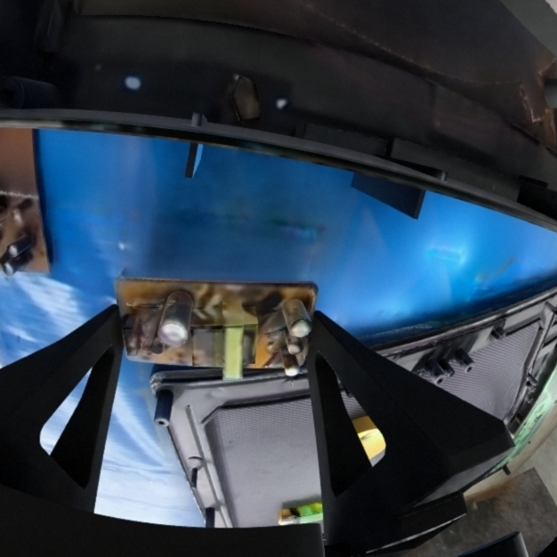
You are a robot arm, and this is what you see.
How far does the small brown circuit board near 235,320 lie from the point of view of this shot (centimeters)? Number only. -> 9.1
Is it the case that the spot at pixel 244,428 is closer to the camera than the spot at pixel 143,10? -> no
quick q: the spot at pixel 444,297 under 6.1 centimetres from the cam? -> no
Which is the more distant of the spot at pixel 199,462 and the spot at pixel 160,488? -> spot at pixel 160,488
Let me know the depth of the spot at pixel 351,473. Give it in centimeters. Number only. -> 8.7
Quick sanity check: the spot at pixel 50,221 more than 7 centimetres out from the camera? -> yes
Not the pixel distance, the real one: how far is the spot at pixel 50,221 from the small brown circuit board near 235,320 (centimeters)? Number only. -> 8.1
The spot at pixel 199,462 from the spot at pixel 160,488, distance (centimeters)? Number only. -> 6.8
